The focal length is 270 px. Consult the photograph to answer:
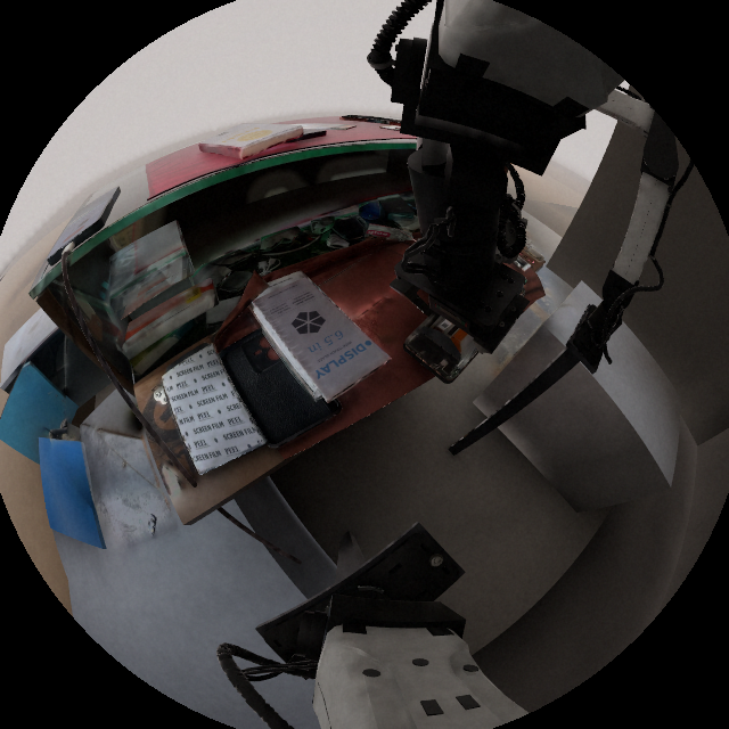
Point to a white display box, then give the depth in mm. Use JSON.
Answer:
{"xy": [358, 355], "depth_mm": 290}

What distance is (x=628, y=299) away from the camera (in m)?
0.295

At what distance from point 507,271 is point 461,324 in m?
0.063

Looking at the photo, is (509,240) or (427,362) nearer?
(509,240)

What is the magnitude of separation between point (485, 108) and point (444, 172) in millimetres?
45

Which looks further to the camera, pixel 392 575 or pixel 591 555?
pixel 591 555

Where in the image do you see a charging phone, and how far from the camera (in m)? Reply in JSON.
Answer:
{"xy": [108, 205], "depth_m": 0.161}

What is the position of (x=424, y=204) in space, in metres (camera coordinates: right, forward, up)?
(0.035, 0.135, 0.095)

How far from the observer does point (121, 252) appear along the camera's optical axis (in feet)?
1.031

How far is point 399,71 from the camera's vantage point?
0.065m

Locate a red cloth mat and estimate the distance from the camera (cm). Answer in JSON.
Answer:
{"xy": [165, 178], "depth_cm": 20.1}

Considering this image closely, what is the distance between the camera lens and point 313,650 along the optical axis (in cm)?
7.8

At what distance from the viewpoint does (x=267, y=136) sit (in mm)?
212

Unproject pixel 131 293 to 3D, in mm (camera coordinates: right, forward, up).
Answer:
(-331, 267, 101)

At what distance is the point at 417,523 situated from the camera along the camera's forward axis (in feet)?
0.764

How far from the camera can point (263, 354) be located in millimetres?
321

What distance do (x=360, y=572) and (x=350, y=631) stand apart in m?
0.159

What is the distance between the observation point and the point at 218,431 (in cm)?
25.4

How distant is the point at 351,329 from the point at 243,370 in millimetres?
144

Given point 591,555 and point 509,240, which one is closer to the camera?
point 509,240
